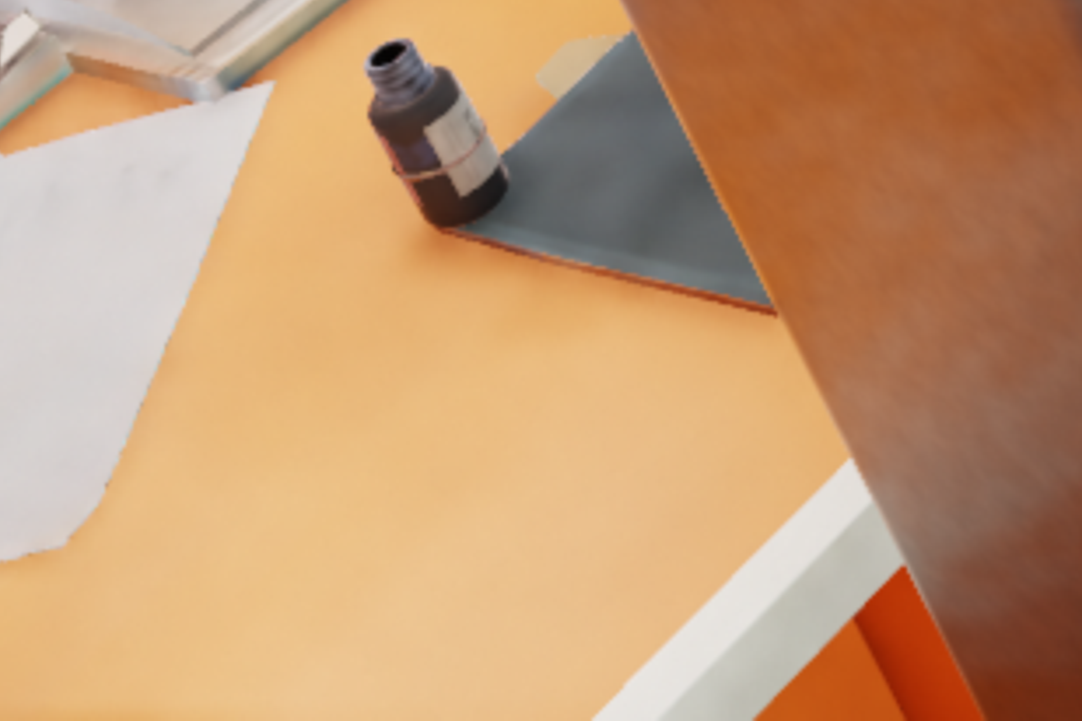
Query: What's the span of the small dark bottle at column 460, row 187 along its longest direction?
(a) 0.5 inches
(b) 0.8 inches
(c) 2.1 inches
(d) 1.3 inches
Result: c
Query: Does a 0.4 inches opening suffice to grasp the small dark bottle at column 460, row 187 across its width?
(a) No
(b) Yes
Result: a
